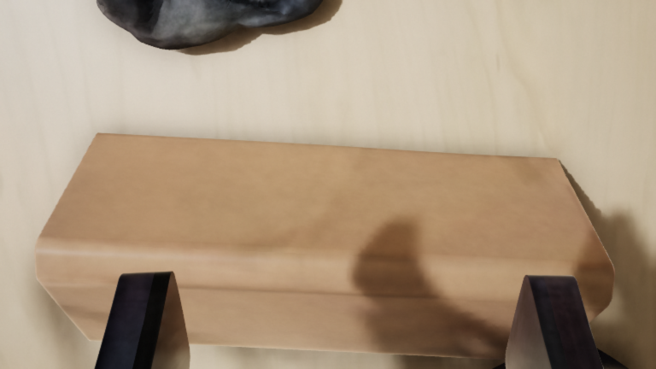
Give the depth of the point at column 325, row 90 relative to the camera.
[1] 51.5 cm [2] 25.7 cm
2
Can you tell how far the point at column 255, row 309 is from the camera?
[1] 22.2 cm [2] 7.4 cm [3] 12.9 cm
1
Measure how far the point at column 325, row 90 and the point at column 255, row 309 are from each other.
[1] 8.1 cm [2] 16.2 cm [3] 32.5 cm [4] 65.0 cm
1
